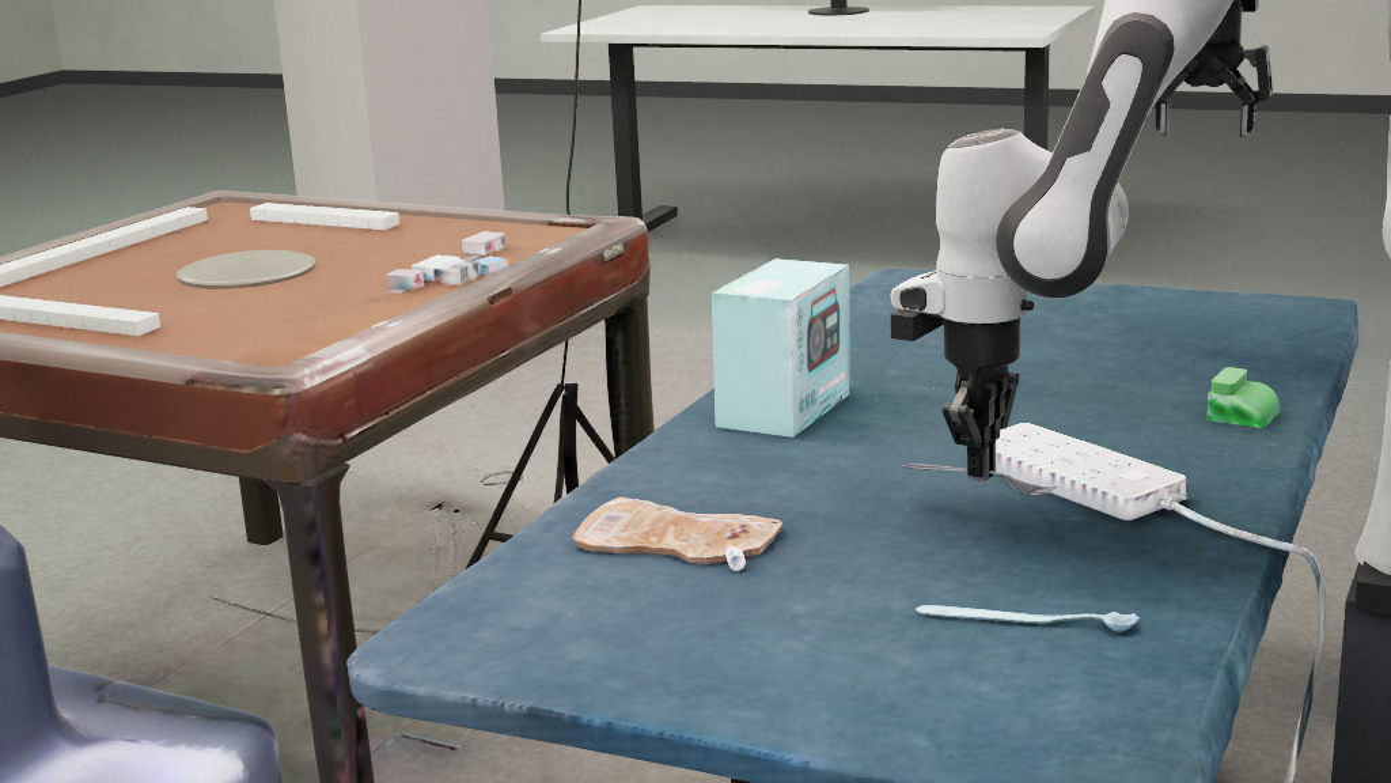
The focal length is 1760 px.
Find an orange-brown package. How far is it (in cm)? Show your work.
Location: (669, 525)
Opposite edges: (582, 521), (770, 543)
Size in the image = sqrt((770 - 582)^2 + (543 - 521)^2) = 189 px
Real size ≈ 19.6 cm
Depth = focal length * real size / size in the image = 1760 * 19.6 / 189 = 182.5 cm
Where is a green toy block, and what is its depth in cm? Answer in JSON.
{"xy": [1240, 394], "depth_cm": 203.1}
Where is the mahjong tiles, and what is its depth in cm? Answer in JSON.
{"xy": [22, 272], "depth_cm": 285.2}
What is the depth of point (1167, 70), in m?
1.520
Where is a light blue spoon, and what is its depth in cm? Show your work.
Location: (1109, 619)
Opposite edges: (922, 605), (1135, 623)
Size in the image = sqrt((1135 - 922)^2 + (623 - 605)^2) = 214 px
Real size ≈ 19.0 cm
Depth = focal length * real size / size in the image = 1760 * 19.0 / 214 = 156.3 cm
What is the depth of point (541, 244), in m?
2.929
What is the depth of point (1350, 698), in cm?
162.2
